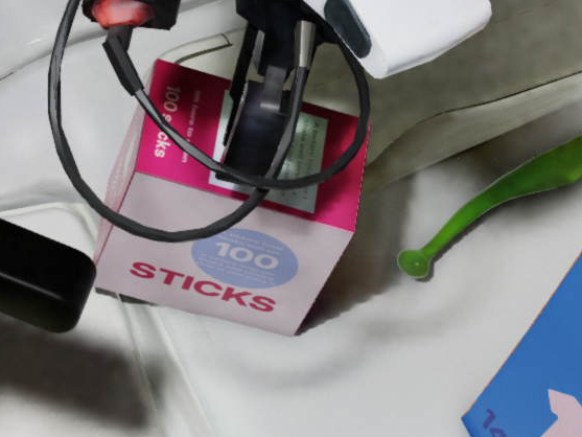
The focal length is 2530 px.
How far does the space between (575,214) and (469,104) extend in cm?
9.3

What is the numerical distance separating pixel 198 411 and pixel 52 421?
0.086m

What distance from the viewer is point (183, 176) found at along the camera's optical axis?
1328mm

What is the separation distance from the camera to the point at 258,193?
1126 mm

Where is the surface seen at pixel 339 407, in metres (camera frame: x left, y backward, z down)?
(-0.027, -1.440, 0.107)

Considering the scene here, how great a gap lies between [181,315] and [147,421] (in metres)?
0.064

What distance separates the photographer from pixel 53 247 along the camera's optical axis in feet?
3.891

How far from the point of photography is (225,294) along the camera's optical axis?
4.669 ft

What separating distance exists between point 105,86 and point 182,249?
16.3 cm

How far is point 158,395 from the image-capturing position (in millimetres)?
1457

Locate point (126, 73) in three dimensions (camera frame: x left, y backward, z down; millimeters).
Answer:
(72, -1113, -64)

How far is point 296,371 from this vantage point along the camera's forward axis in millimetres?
1445

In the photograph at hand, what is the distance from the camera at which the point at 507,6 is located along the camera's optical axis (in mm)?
1582

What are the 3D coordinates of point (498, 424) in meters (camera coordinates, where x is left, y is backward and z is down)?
(-0.115, -1.410, 0.115)

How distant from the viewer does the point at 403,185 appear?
59.71 inches

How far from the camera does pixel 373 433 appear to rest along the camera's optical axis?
1436 millimetres
